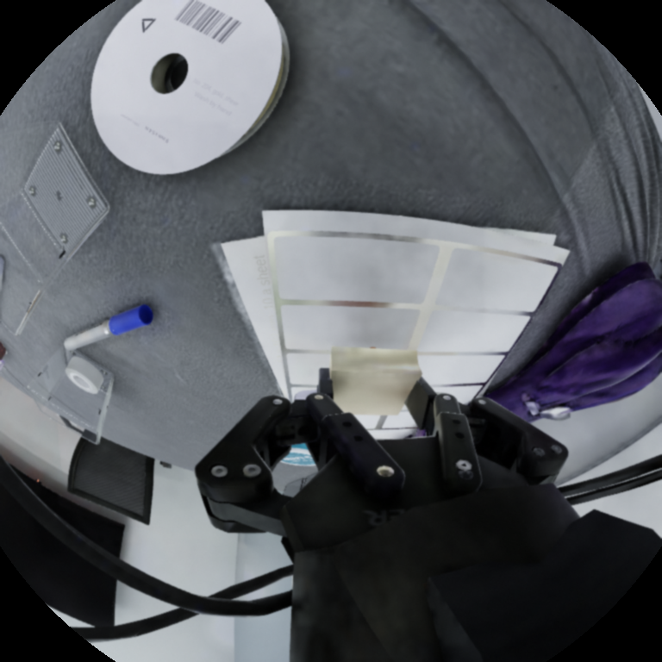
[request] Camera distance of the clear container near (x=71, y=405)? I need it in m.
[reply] 0.18 m.
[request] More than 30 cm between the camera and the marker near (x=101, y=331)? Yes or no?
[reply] No.
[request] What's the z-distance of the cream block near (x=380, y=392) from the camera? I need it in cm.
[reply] 16 cm.
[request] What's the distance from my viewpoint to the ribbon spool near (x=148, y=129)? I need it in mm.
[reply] 80 mm.
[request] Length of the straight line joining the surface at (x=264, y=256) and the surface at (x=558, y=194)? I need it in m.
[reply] 0.19 m.
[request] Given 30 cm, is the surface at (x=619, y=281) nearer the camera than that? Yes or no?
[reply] Yes.
